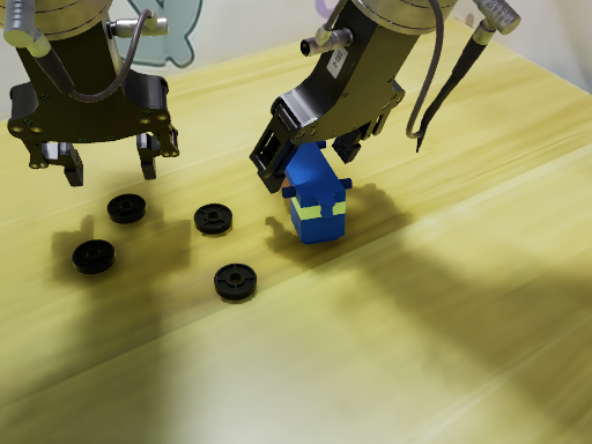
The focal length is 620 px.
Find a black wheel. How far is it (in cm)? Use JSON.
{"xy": [90, 265], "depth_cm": 39.8}
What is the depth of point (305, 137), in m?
0.365
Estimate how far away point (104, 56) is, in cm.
30.8
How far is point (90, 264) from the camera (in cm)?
39.8
